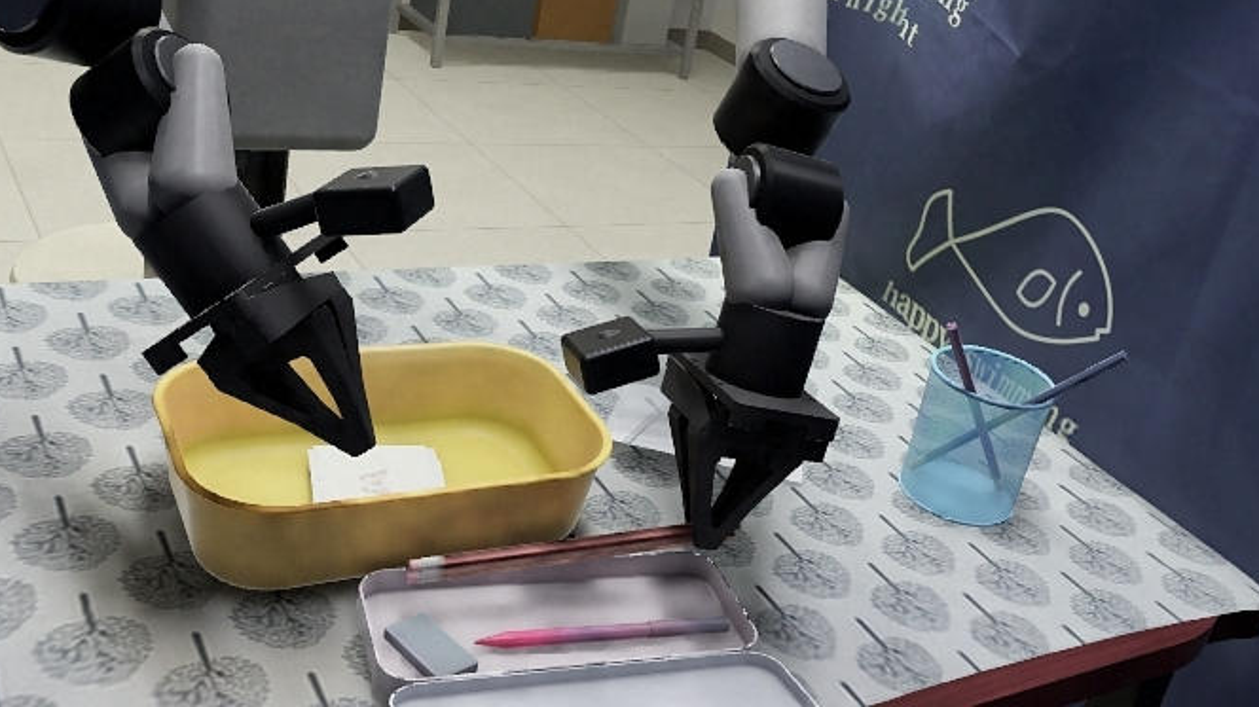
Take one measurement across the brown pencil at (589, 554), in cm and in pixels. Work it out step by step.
True size ≈ 15.9 cm
Opposite edges: (406, 579), (692, 541)
Size in the image = √((692 − 406)² + (579 − 541)²) = 289 px
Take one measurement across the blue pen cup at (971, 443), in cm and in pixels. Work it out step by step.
True size ≈ 13.0 cm
Opposite edges: (946, 521), (1002, 352)
Size in the image = √((1002 − 946)² + (521 − 352)²) = 178 px
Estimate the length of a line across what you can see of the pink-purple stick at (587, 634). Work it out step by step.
True size ≈ 14.3 cm
Opposite edges: (474, 642), (729, 624)
Size in the image = √((729 − 474)² + (642 − 624)²) = 256 px
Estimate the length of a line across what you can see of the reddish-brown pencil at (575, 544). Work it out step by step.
True size ≈ 15.6 cm
Opposite edges: (409, 566), (691, 529)
Size in the image = √((691 − 409)² + (566 − 529)²) = 284 px
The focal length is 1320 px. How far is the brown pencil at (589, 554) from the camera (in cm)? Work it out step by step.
Depth = focal length × true size ÷ size in the image = 1320 × 15.9 ÷ 289 = 72.6 cm
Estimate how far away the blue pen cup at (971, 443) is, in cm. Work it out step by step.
Depth = focal length × true size ÷ size in the image = 1320 × 13.0 ÷ 178 = 96.4 cm
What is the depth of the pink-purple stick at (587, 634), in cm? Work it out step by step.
Depth = focal length × true size ÷ size in the image = 1320 × 14.3 ÷ 256 = 73.7 cm
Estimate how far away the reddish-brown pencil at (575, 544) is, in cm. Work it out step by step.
Depth = focal length × true size ÷ size in the image = 1320 × 15.6 ÷ 284 = 72.5 cm
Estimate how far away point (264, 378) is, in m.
0.652
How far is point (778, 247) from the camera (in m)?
0.717
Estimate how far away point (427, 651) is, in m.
0.668
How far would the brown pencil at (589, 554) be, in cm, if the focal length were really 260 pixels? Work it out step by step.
Depth = focal length × true size ÷ size in the image = 260 × 15.9 ÷ 289 = 14.3 cm
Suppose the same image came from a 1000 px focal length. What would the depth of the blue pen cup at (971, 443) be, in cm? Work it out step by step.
Depth = focal length × true size ÷ size in the image = 1000 × 13.0 ÷ 178 = 73.0 cm
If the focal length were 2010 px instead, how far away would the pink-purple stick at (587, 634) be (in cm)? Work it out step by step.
Depth = focal length × true size ÷ size in the image = 2010 × 14.3 ÷ 256 = 112.3 cm
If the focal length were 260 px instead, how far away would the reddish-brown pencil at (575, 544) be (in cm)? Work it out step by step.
Depth = focal length × true size ÷ size in the image = 260 × 15.6 ÷ 284 = 14.3 cm
